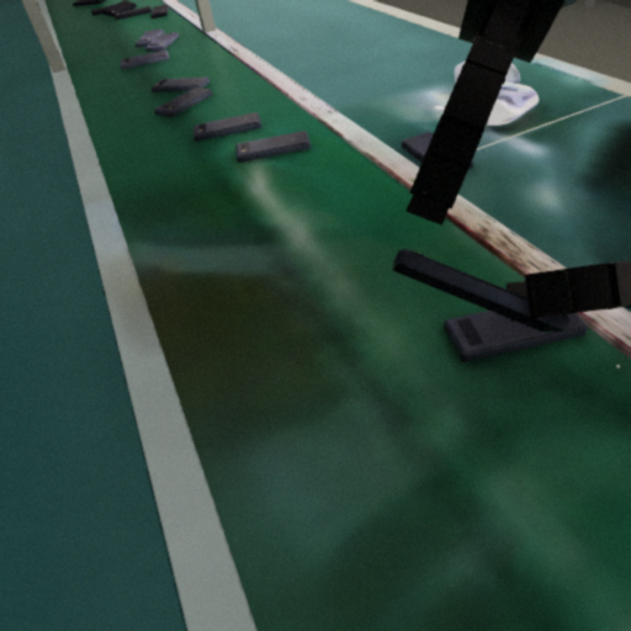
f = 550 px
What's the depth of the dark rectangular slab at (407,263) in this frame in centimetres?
34.5

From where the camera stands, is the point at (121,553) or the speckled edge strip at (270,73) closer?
point at (121,553)

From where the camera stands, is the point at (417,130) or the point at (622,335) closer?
point at (622,335)

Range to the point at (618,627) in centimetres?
31.2

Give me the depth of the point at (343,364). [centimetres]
49.2

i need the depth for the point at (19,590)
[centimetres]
37.5

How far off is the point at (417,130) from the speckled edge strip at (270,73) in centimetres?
42.8

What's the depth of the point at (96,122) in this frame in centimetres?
104.2

